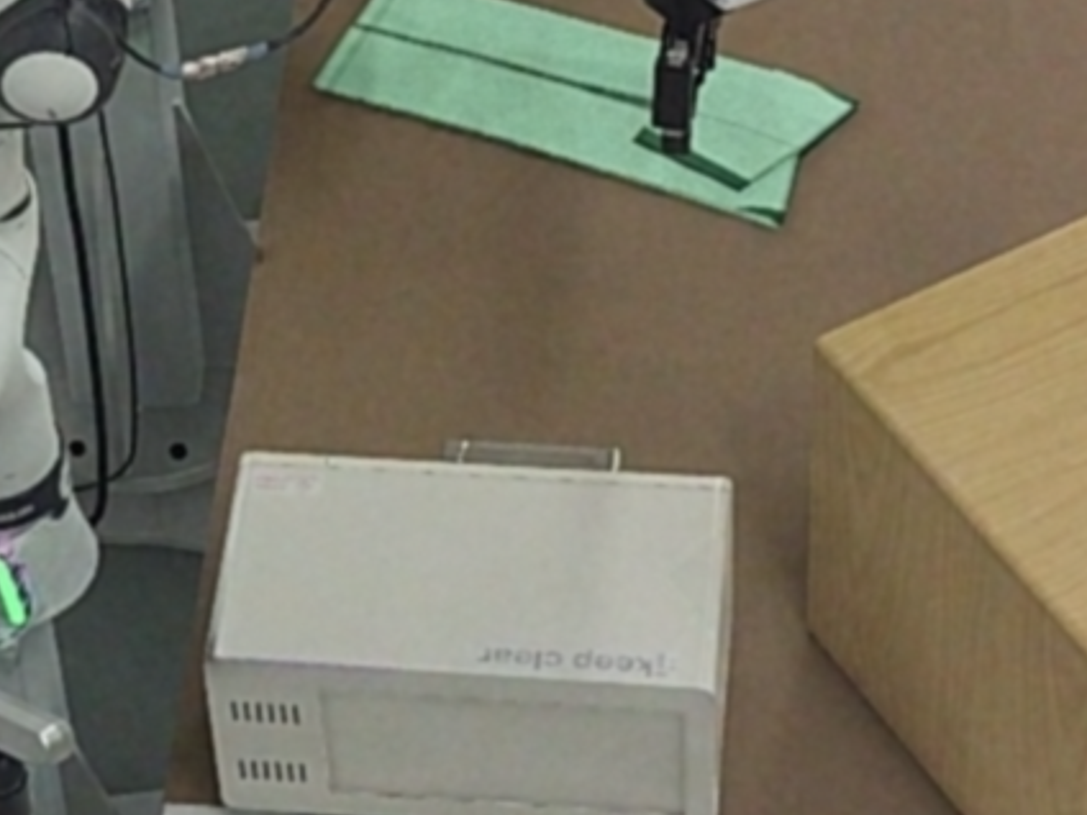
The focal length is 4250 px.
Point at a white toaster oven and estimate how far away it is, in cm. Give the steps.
Position in the image: (334, 629)
Opposite edges: (213, 613), (727, 649)
Span in pixels = √((727 - 213)² + (649 - 613)²) = 515 px
True span ≈ 37.0 cm
Depth = focal length × true span / span in pixels = 4250 × 37.0 / 515 = 305.3 cm
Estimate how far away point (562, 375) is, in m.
3.48
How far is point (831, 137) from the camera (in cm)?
363.5
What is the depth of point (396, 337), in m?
3.53
